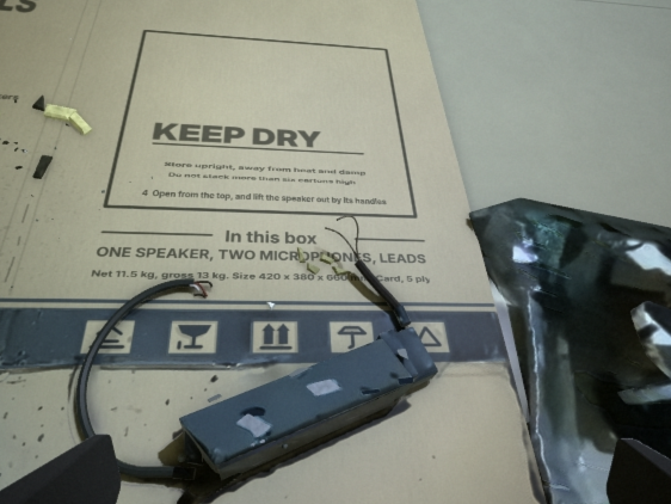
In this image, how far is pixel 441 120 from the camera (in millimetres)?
766

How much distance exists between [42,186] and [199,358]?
28.5 cm

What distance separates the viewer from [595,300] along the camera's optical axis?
0.623m

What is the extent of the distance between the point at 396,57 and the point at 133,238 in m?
0.494

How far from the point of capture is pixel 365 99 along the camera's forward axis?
76.8 cm

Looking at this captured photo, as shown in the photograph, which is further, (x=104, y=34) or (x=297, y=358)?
(x=104, y=34)

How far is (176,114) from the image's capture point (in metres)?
0.702

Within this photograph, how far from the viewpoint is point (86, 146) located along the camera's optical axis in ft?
2.141

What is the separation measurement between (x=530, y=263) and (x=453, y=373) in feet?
0.591

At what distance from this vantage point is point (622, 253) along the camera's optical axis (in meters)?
0.644

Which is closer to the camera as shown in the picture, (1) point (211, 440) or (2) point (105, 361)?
(1) point (211, 440)

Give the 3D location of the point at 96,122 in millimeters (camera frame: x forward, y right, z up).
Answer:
(676, -305, 165)

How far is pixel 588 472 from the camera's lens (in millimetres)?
517

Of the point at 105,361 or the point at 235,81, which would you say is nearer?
the point at 105,361

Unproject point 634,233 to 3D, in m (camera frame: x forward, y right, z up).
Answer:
(0.648, 0.363, 0.023)

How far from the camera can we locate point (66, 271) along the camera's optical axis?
0.558 m

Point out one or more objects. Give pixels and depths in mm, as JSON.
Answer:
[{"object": "dark rectangular electrical box", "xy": [383, 373], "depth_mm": 498}]

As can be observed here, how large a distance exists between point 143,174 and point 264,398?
326 mm
